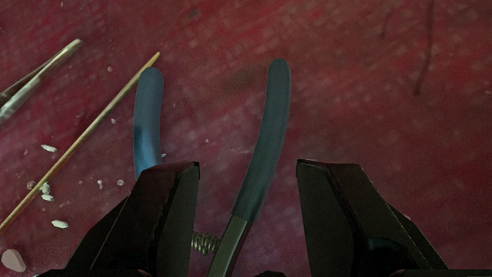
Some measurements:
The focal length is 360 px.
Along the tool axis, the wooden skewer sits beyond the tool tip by 3.5 inches.
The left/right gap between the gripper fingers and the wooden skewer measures 5.4 inches left.
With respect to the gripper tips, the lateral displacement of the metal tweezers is 6.5 inches left.
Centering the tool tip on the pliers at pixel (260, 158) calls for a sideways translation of 0.2 inches right.
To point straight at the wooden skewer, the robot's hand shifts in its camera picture down.
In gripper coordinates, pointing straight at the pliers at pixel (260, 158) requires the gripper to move down.
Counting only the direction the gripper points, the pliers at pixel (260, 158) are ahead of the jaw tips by 2.3 inches.
